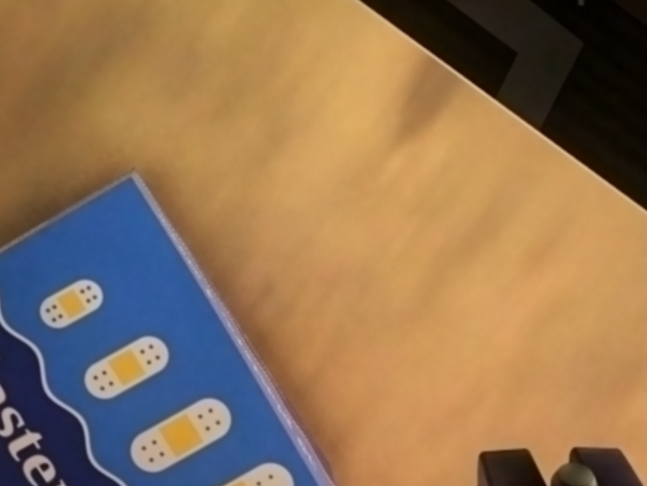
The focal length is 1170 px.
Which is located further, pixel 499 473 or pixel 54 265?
pixel 54 265

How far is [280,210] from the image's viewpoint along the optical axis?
329mm

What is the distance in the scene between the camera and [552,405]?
34.6 centimetres

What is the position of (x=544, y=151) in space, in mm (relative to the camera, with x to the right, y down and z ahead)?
(63, -26, 334)

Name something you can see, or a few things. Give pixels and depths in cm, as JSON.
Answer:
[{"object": "blue plaster box", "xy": [80, 434], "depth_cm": 29.2}]

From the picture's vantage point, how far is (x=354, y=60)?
325 millimetres

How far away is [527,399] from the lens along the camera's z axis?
0.345m

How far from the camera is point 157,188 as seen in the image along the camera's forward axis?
32.5cm

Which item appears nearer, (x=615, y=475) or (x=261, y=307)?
(x=615, y=475)

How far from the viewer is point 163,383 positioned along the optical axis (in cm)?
29.1

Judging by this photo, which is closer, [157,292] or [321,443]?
[157,292]

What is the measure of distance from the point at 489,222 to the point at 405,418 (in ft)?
0.204

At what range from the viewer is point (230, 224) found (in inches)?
12.94

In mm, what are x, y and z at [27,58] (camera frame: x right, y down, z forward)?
(-80, -50, 317)

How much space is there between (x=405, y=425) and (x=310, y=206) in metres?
0.070

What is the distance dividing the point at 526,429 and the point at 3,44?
0.185 metres

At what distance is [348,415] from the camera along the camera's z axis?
1.117 ft

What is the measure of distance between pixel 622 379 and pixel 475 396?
0.146ft
